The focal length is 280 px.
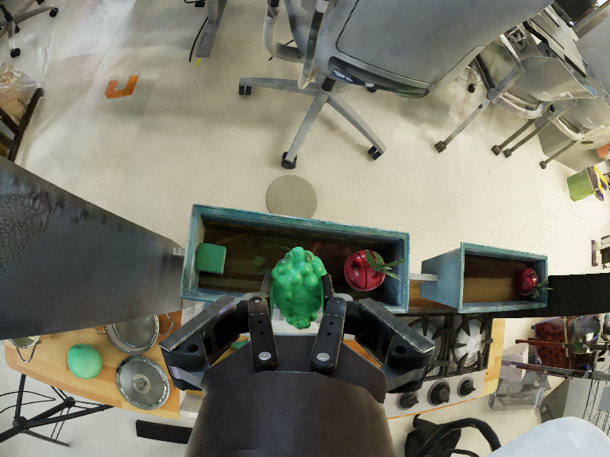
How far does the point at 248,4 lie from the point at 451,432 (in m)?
2.503

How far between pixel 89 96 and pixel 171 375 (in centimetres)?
145.3

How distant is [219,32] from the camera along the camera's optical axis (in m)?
1.185

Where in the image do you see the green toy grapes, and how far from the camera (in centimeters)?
[303, 293], 19.6 centimeters

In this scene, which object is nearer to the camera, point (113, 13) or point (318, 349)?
point (318, 349)

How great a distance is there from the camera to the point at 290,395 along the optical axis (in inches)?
2.88

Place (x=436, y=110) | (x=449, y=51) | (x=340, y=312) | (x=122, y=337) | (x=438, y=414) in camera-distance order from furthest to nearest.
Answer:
(x=436, y=110), (x=438, y=414), (x=449, y=51), (x=122, y=337), (x=340, y=312)

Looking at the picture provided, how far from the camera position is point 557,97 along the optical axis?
0.804 m

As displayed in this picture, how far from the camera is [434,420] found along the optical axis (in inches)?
41.43

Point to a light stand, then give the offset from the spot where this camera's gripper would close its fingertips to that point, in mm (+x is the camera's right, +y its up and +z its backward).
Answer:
[68, 405], offset (-820, -572, -388)

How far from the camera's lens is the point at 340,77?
730 millimetres

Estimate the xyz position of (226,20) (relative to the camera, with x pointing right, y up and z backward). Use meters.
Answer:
(-0.424, 1.131, -1.212)

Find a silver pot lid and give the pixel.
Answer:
(150,385)

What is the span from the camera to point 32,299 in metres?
0.079

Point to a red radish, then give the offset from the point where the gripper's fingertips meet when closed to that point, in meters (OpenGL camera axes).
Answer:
[369,270], offset (0.079, -0.003, -0.097)

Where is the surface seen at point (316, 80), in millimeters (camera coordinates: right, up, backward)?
(49, 633, -1102)

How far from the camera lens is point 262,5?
1287mm

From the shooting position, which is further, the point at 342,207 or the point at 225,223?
the point at 342,207

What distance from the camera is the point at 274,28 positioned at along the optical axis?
25.44 inches

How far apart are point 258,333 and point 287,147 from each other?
3.529ft

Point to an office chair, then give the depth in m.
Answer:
[365,36], 0.579 m

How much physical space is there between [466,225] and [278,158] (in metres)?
0.982
